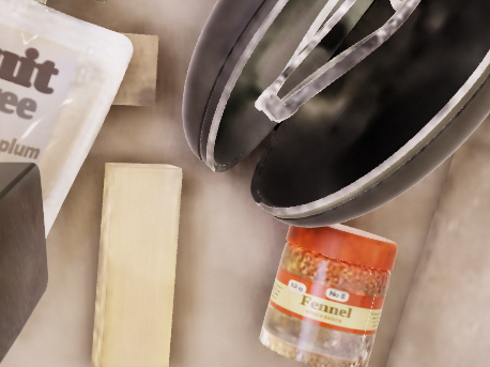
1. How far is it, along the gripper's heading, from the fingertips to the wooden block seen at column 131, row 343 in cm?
It's 12.6 cm.
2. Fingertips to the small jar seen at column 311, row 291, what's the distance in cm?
16.4 cm away.
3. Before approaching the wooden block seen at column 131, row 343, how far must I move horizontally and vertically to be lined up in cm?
That's 5.6 cm to the left and 10.1 cm down.
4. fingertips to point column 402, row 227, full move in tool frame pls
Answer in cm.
In the end effector's frame, the offset from the fingertips to point column 402, row 227 is 5.3 cm to the right, 8.8 cm down and 20.2 cm forward.
